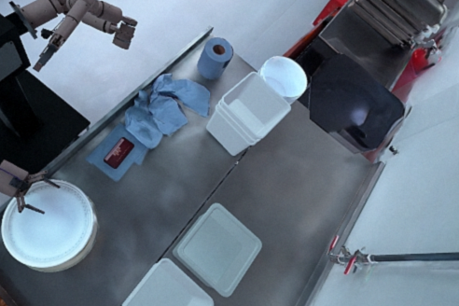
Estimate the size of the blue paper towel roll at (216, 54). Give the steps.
True size ≈ 21.6 cm
Opposite edges: (205, 77), (224, 39)
Size in pixels = √((224 - 205)² + (77 - 39)²) = 42 px
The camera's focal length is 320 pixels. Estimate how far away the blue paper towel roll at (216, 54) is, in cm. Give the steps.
Distance = focal length · true size / size in pixels = 320 · 21.6 / 42 = 164.6 cm
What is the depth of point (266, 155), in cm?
161.8
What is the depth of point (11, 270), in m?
1.19
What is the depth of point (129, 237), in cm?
132.5
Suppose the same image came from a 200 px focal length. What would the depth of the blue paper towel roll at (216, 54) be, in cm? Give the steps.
Distance = focal length · true size / size in pixels = 200 · 21.6 / 42 = 102.9 cm
